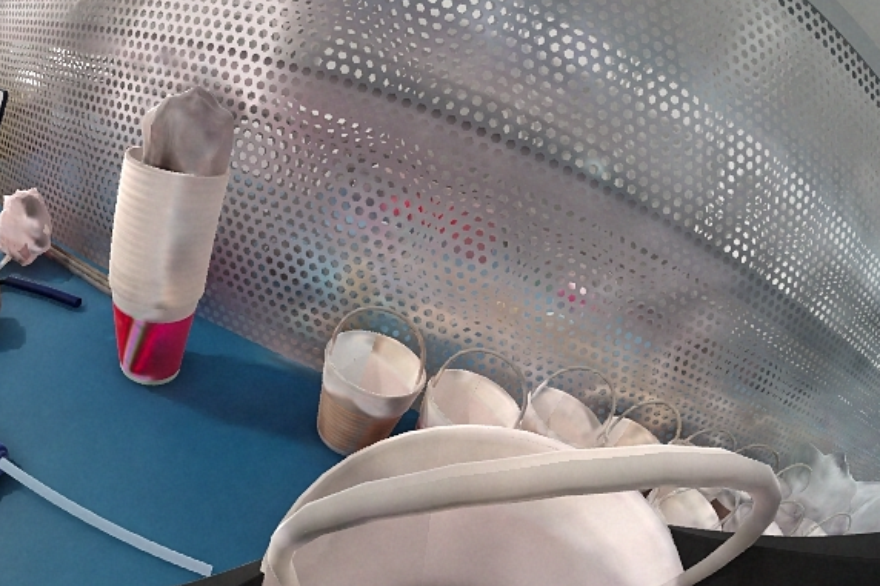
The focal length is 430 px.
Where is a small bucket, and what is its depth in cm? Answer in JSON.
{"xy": [394, 377], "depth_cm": 33.2}
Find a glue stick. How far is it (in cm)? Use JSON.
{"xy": [193, 565], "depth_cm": 17.5}
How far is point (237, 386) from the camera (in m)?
0.318
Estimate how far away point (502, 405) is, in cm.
32.1
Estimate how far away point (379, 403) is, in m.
0.268
